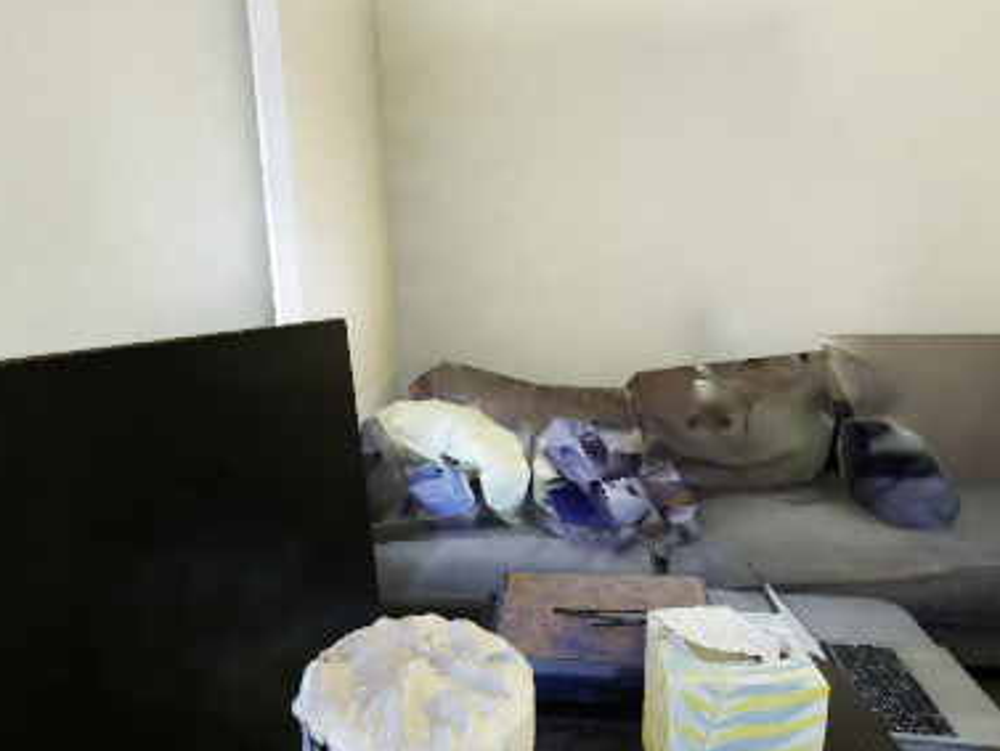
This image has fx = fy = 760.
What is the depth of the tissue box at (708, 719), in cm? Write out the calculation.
Actual size ≈ 14.3 cm
Opposite edges: (644, 716), (824, 725)
Size in pixels = √((824 − 644)² + (725 − 716)²) = 180 px
Distance = focal length × actual size ÷ size in pixels = 760 × 14.3 ÷ 180 = 60.4 cm
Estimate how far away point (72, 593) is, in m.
0.308
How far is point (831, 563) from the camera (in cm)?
180.3
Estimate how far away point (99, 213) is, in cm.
111.1
